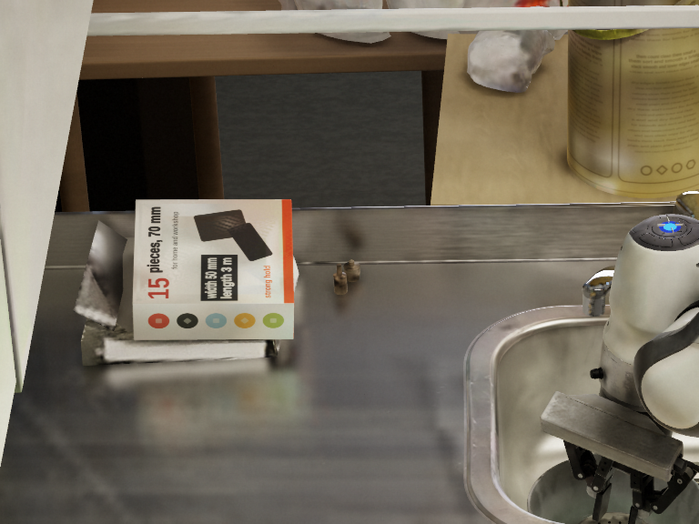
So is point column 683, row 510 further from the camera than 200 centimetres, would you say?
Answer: Yes.
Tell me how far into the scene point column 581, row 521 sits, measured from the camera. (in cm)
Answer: 279 centimetres.
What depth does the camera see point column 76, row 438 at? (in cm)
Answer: 275 centimetres.
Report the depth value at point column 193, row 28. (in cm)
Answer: 286 centimetres.
